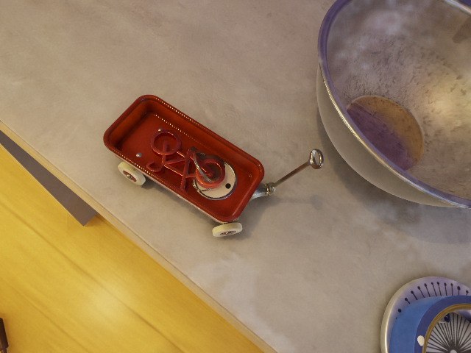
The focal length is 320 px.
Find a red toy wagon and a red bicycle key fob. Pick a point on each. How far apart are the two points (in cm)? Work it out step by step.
Red toy wagon: at (151, 115), depth ≈ 23.2 cm
Red bicycle key fob: at (202, 173), depth ≈ 20.8 cm
Gap across the image ≈ 5.7 cm
Depth gap = 23.2 − 20.8 = 2.4 cm
Distance = √(gap across the image² + depth gap²) = √(5.7² + 2.4²) = 6.2 cm
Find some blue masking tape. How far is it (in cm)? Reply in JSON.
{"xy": [416, 340], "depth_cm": 19.8}
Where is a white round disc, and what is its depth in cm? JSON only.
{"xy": [426, 287], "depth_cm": 24.0}
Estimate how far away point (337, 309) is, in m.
0.23
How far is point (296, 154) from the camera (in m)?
0.27
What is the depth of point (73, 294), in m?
0.88
